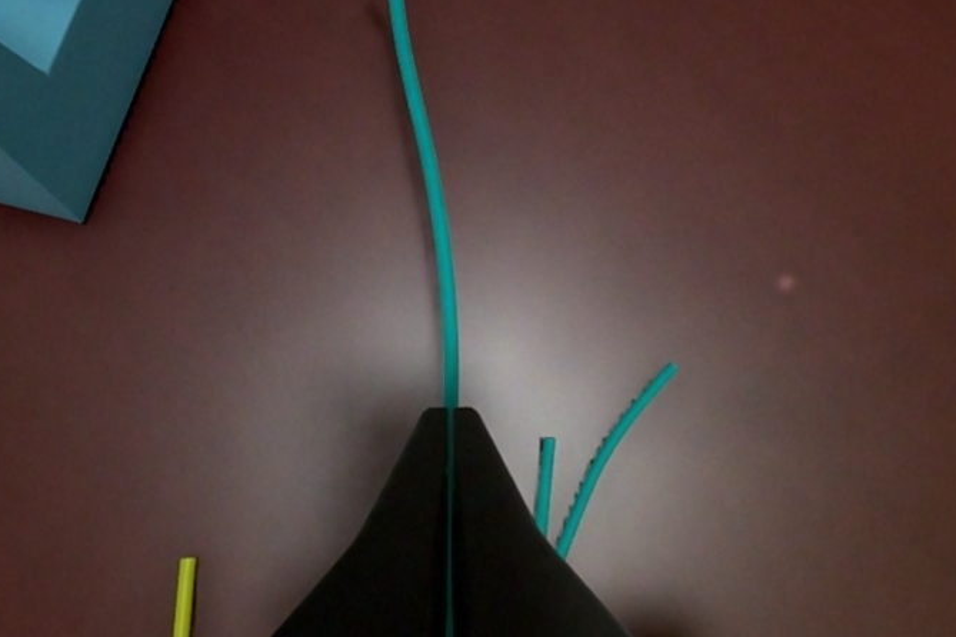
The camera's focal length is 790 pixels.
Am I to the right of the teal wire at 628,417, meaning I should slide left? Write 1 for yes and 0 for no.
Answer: 0
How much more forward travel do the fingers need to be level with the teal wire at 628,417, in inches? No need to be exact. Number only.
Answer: 1
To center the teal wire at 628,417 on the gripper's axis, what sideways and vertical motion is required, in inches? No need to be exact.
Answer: right: 1; down: 1
